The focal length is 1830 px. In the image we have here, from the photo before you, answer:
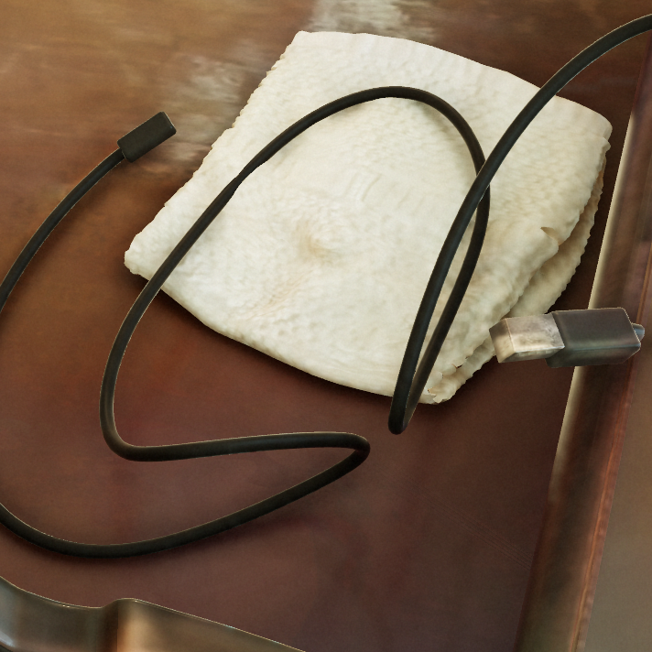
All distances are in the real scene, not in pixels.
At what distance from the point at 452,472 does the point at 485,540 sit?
0.027 m

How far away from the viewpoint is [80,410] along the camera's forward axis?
1.964ft

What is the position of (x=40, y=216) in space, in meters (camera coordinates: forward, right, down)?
(0.655, -0.102, -0.039)

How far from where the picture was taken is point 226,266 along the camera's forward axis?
2.037 feet

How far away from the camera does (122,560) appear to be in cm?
56.2

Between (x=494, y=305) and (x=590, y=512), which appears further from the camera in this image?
(x=494, y=305)

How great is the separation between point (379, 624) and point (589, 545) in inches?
5.41

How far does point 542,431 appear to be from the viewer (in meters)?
0.595

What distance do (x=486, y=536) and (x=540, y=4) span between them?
0.255m

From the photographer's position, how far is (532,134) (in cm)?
65.0

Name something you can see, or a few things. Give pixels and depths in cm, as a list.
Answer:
- cable (412, 386): 55.8 cm

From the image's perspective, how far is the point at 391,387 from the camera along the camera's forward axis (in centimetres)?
59.6

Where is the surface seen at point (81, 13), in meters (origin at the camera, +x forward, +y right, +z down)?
(0.725, -0.097, -0.124)

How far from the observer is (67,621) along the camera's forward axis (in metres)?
0.421

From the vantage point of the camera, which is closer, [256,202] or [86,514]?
[86,514]

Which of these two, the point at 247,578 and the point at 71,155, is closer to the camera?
the point at 247,578

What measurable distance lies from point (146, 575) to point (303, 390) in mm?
86

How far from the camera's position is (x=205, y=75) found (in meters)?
0.703
